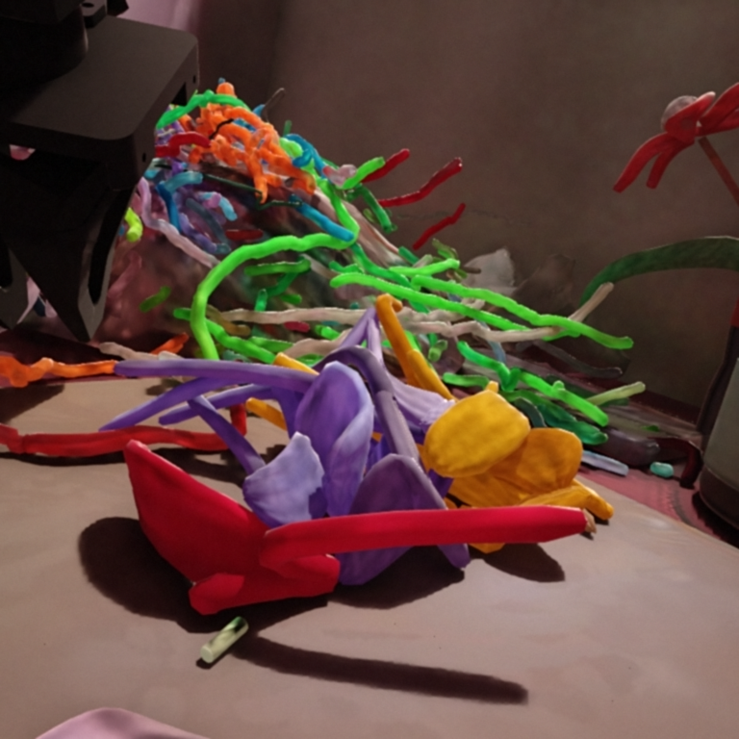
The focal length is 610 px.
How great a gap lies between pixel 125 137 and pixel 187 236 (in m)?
0.167

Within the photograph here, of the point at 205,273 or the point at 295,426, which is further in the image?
the point at 205,273

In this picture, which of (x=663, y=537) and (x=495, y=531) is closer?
(x=495, y=531)

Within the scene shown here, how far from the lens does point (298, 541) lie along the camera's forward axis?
0.380ft

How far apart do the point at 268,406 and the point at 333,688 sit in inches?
4.03

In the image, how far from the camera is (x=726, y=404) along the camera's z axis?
0.242m

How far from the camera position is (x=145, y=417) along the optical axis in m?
0.187

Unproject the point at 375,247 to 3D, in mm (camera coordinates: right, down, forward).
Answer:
(4, -73, 365)

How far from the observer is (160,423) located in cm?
20.6

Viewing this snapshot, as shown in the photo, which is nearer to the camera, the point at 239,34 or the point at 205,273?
the point at 205,273

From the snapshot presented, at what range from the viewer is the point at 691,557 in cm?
19.3

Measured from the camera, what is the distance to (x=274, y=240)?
27.0cm

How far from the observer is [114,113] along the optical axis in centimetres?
14.3

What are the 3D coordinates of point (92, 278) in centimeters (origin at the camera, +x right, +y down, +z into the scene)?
(-9.9, -3.2, 21.7)

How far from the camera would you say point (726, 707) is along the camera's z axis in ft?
0.416

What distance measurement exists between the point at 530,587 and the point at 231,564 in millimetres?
79

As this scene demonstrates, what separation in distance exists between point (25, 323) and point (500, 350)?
240 mm

